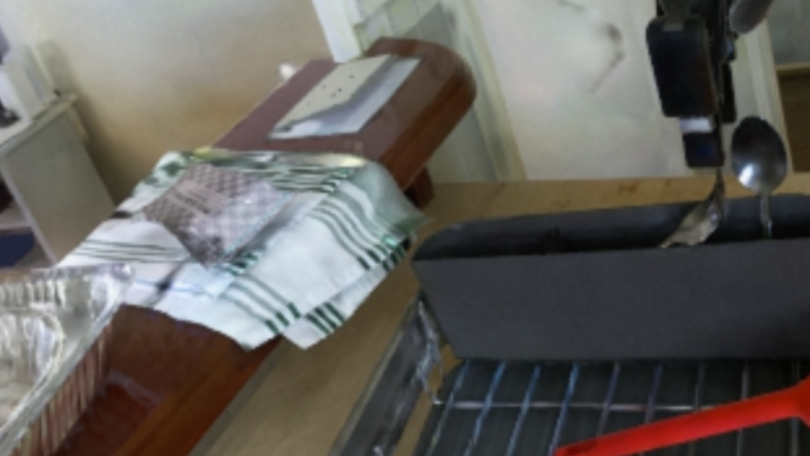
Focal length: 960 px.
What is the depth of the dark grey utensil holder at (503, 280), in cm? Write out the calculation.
Real span ≈ 11.2 cm
Edge pixels: (635, 206), (635, 358)
Span in pixels = 358 - 206 = 152 px
Distance = focal length * real span / span in pixels = 960 * 11.2 / 152 = 70.7 cm
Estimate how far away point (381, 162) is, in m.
0.907
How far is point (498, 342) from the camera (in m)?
0.745
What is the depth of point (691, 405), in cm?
65.5
